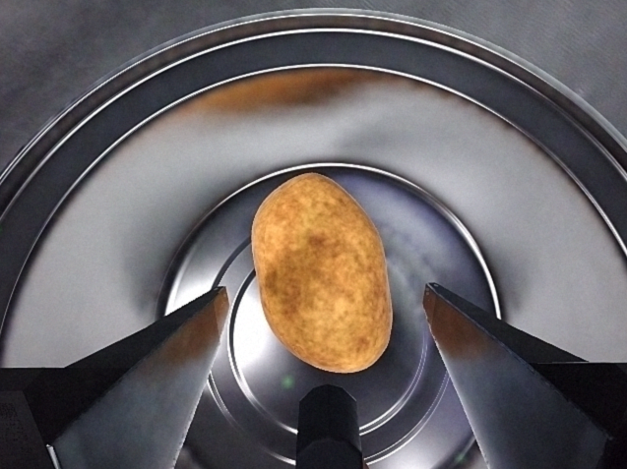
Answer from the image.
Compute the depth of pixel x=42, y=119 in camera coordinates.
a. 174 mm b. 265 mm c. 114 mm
b
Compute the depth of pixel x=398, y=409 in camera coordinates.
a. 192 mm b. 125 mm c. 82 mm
a
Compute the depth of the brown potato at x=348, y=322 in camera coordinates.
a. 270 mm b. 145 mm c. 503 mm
b
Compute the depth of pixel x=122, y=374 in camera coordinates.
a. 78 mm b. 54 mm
a
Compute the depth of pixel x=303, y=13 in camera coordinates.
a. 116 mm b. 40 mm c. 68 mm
a
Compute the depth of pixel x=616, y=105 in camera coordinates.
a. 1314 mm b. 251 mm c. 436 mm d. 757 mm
b
